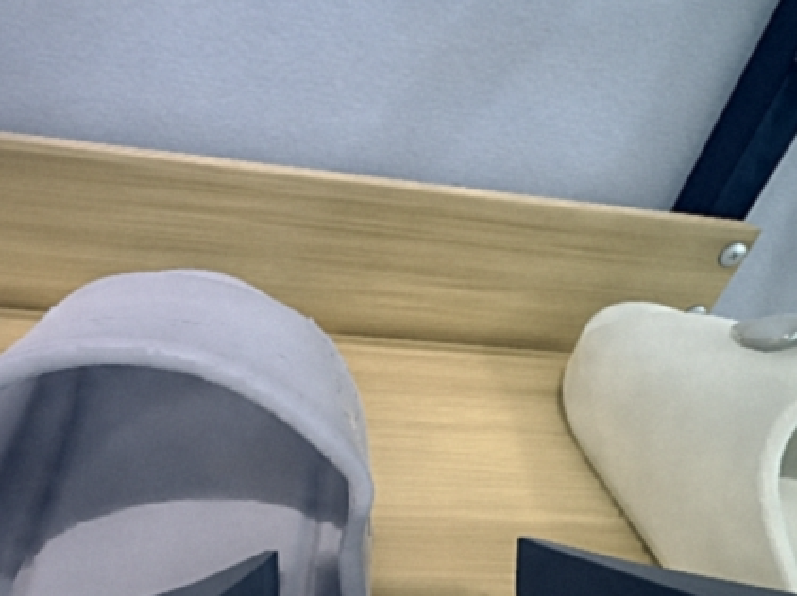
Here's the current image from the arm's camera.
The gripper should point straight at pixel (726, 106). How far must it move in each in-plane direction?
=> right by 17.1 centimetres / up by 15.3 centimetres
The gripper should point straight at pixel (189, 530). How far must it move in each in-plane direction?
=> left by 5.3 centimetres / up by 0.0 centimetres
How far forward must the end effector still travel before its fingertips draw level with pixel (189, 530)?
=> roughly 1.8 centimetres
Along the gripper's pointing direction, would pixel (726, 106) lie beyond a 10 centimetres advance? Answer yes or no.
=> yes
